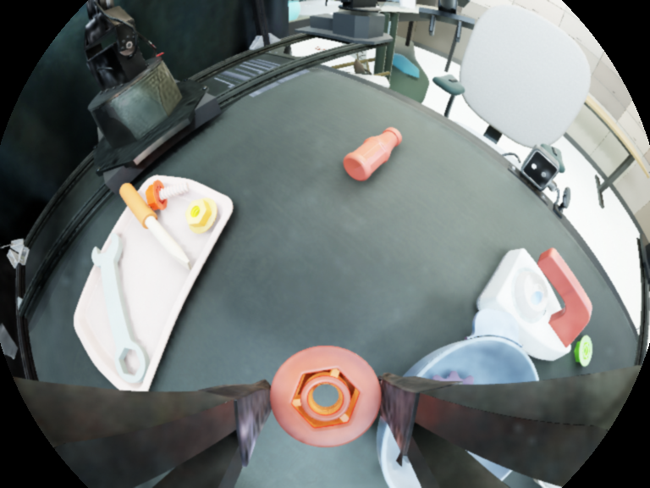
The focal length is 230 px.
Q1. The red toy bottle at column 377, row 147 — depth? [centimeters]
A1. approx. 20.9 cm

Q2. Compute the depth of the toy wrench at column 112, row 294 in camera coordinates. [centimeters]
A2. approx. 15.9 cm

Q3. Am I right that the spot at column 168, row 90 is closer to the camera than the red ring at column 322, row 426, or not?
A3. no

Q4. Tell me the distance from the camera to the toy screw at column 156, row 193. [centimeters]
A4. approx. 19.5 cm

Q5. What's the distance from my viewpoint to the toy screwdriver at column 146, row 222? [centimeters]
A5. approx. 18.6 cm

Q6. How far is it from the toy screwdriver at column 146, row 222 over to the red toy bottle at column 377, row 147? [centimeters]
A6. approx. 24.0 cm

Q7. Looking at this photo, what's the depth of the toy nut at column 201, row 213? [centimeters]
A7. approx. 19.0 cm

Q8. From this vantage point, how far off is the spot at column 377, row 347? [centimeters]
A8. approx. 16.0 cm

